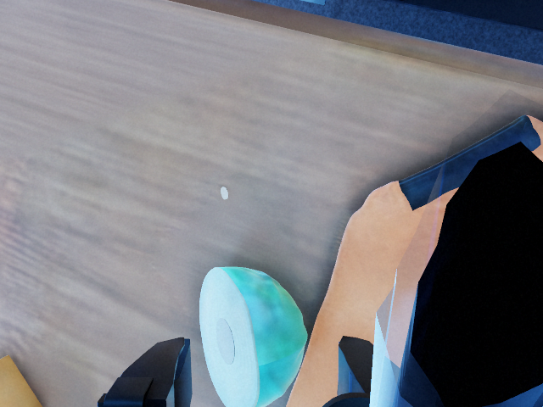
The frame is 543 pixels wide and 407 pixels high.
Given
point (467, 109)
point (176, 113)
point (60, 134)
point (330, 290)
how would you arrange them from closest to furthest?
1. point (467, 109)
2. point (330, 290)
3. point (176, 113)
4. point (60, 134)

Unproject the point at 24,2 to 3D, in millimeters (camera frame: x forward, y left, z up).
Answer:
(271, 120, 98)

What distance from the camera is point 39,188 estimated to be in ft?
0.931

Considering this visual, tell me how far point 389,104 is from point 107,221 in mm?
145

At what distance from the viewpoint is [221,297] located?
0.217 metres

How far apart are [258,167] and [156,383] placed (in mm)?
106

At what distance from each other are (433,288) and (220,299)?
20.2 centimetres

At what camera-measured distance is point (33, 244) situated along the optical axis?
11.44 inches

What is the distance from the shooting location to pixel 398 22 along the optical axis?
0.944 meters

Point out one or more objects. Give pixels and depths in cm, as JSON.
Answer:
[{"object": "green half fruit", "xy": [260, 339], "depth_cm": 19.6}]

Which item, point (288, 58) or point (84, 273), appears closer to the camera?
point (288, 58)

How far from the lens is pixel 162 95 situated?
0.250 metres

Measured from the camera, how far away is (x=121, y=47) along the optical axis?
254 mm

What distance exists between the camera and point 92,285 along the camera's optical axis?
0.279m

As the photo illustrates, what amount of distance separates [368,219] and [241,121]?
6.8 cm

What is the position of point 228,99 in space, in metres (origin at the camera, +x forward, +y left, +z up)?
(0.238, 0.018, 0.044)

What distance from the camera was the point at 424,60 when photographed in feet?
0.679

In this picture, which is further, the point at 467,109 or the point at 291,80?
the point at 291,80
